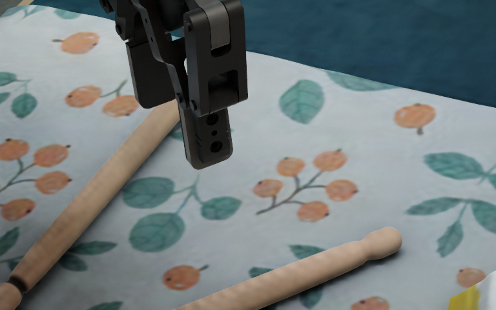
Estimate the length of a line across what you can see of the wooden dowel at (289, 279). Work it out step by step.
True size ≈ 1.6 cm
Opposite edges: (284, 265), (295, 294)
Size in the image = √((295 - 284)² + (294 - 265)²) = 31 px
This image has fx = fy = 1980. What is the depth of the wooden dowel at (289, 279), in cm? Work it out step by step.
Depth = focal length × true size / size in the image = 1980 × 1.6 / 31 = 102.2 cm
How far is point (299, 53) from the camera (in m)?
1.25
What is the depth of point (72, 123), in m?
1.22
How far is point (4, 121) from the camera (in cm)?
122.5
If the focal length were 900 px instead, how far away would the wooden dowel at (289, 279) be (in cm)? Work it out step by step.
Depth = focal length × true size / size in the image = 900 × 1.6 / 31 = 46.5 cm
